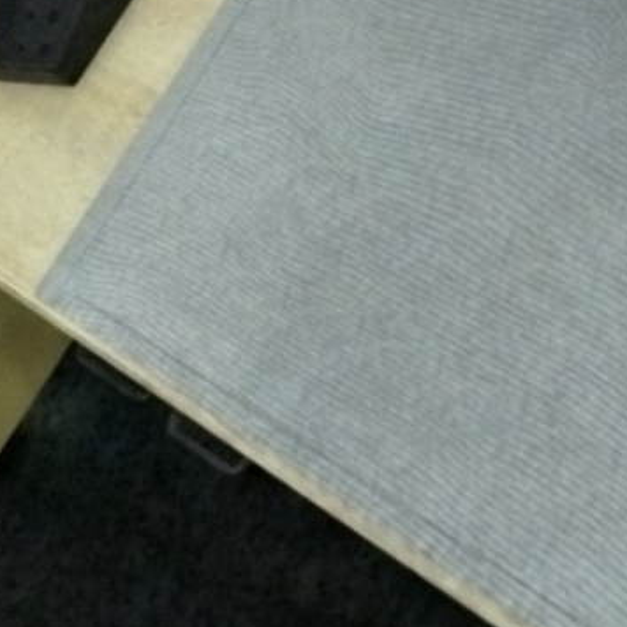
Question: Give an estimate of the distance between the grey cloth mat located at (x=516, y=154) and the point at (x=120, y=199).
A: 386 mm B: 192 mm
Answer: B

Question: What's the camera's distance to the grey cloth mat located at (x=516, y=154)?
A: 650 mm B: 1283 mm
Answer: A

Question: The point at (x=457, y=293) to the point at (x=148, y=379), how far?
A: 260 mm B: 141 mm
Answer: B

Question: How far away from the viewer does the point at (x=483, y=587) sit?
A: 2143 mm B: 4088 mm C: 1124 mm D: 589 mm
Answer: D

Question: What's the distance to the point at (x=564, y=398) from the camera position?
A: 2886 mm B: 598 mm C: 1314 mm D: 272 mm
Answer: B

Question: The point at (x=120, y=199) vs the point at (x=457, y=293): how much deeper into the scene is the first?
A: 81 mm B: 119 mm
Answer: B

